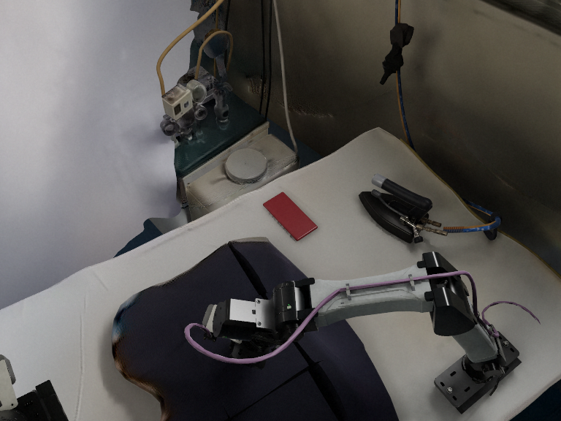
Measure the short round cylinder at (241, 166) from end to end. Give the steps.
True size ≈ 13.1 cm
Opposite edges: (225, 166), (268, 166)
Size in the image = 268 - 225 = 43 px
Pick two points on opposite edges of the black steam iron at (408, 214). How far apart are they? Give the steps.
True size ≈ 23.8 cm
Opposite edges: (368, 191), (444, 236)
Size in the image = √((444 - 368)² + (236 - 191)²) = 88 px
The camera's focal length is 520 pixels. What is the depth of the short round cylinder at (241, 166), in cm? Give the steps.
Distance = focal length × true size / size in the image = 520 × 13.1 / 43 = 158.4 cm
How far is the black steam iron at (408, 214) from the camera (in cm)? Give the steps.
Distance = focal length × true size / size in the image = 520 × 23.8 / 88 = 140.6 cm
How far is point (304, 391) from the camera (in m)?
0.974
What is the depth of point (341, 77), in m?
2.093
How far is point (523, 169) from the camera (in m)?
1.726
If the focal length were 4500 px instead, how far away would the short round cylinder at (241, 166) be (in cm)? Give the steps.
Distance = focal length × true size / size in the image = 4500 × 13.1 / 43 = 1370.9 cm
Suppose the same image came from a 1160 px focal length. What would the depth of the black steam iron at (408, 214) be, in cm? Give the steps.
Distance = focal length × true size / size in the image = 1160 × 23.8 / 88 = 313.7 cm
